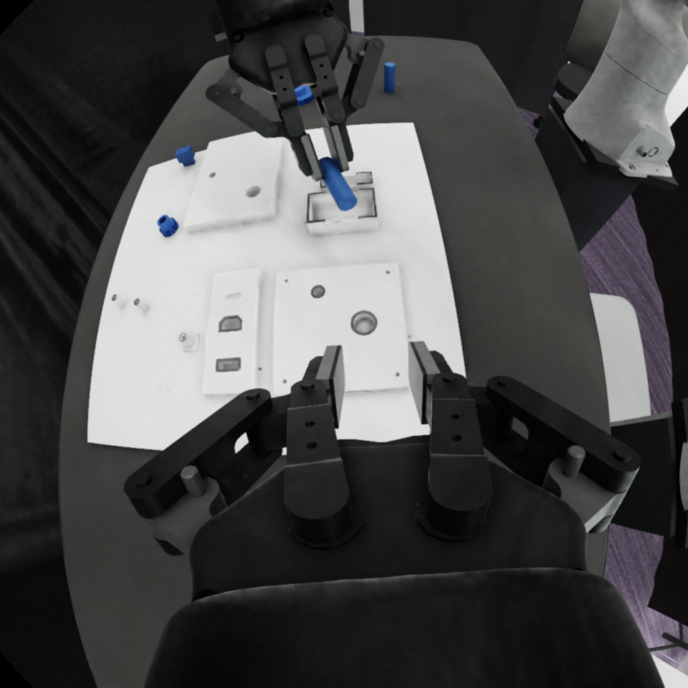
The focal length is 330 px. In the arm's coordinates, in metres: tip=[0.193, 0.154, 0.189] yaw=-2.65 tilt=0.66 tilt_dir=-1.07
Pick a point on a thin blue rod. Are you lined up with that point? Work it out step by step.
Thin blue rod: at (336, 180)
Going straight down, the gripper lands at: (376, 399)
Offset right in the picture ≈ -0.021 m
Offset up in the picture ≈ 0.143 m
Picture right, in the arm's axes = (cos(yaw), sin(yaw)) = (cos(-2.65), sin(-2.65)) = (-0.882, -0.472)
Picture up, in the arm's axes = (-sin(yaw), cos(yaw)) = (0.472, -0.882)
Move = offset right * picture right + offset up * picture up = -0.021 * (-0.882, -0.472) + 0.143 * (0.472, -0.882) = (0.086, -0.116) m
Goal = tip + move = (0.193, 0.154) + (0.086, -0.116) = (0.279, 0.038) m
Distance to move = sqrt(0.086^2 + (-0.116)^2) = 0.144 m
Lined up (within 0.02 m)? 0.144 >= 0.02, so no
